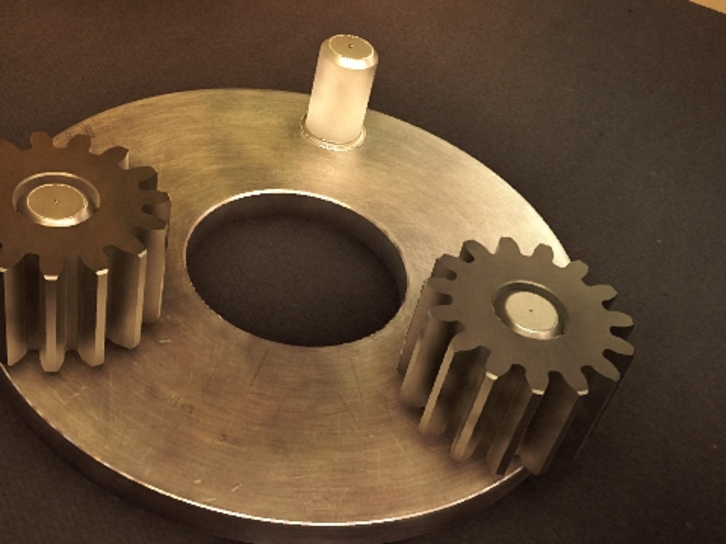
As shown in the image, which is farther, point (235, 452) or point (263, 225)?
point (263, 225)

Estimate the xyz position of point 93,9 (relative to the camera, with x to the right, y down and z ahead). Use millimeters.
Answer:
(-80, -78, 312)

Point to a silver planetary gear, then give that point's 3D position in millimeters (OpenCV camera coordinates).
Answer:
[504,393], at (26, 23, 195)

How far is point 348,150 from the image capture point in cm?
27.2

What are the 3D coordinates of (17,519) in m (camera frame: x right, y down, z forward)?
(-0.061, 0.044, 0.186)

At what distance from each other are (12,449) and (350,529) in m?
0.07

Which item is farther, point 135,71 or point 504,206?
point 135,71

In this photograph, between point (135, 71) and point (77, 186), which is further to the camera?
point (135, 71)

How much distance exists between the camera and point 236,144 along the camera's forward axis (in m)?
0.26

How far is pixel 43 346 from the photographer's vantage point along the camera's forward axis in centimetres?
19.5

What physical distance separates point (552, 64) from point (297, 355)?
0.17m

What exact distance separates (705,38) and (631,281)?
15.2 cm

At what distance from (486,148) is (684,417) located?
0.10m

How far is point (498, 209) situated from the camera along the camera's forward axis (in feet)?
0.87

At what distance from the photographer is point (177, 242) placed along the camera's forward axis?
0.23 m

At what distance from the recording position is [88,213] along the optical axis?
19.8 centimetres

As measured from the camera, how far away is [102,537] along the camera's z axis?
0.613ft

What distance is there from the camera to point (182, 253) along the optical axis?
232 mm
